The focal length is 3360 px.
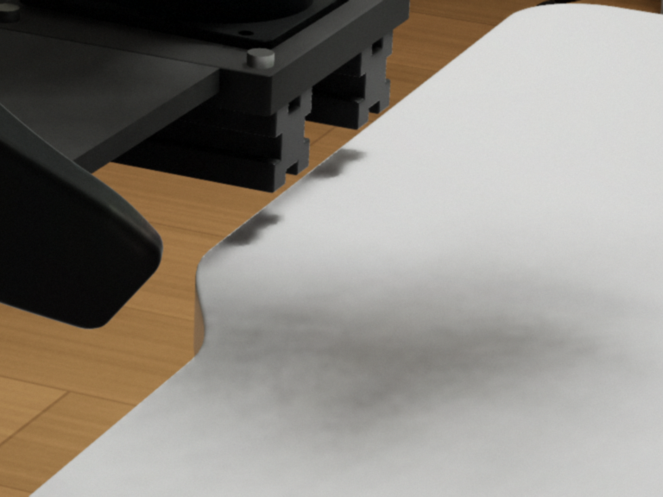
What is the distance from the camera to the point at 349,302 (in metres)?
1.07

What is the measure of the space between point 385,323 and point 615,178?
16.5cm

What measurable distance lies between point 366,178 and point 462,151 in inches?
1.86

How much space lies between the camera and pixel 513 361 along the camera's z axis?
1036 millimetres

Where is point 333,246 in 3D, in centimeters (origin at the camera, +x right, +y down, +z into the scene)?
(0.1, -0.1, 111.9)

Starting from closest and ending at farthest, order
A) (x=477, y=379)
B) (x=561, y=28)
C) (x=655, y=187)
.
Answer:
1. (x=477, y=379)
2. (x=655, y=187)
3. (x=561, y=28)

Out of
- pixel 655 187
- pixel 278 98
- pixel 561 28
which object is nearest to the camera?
pixel 278 98

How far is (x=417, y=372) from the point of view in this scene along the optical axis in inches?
40.35

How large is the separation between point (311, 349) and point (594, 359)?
8.8cm

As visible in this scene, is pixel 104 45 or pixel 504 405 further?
pixel 104 45

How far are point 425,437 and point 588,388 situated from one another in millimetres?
64

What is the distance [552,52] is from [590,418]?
1.147ft

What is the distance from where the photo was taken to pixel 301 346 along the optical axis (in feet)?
3.41

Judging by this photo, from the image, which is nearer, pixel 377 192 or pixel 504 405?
pixel 504 405

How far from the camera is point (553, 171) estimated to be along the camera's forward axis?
1.20 metres

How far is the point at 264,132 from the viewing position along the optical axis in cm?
110.9

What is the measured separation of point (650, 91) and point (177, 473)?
1.285 feet

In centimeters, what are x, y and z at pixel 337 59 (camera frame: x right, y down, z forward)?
(0.2, -6.4, 114.1)

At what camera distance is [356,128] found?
1178 millimetres

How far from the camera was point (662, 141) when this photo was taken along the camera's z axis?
1.23 m

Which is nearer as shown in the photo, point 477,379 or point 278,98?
point 477,379

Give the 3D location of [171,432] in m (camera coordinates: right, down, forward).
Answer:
(-0.046, 0.054, 0.977)

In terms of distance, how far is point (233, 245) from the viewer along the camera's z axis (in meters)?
1.12
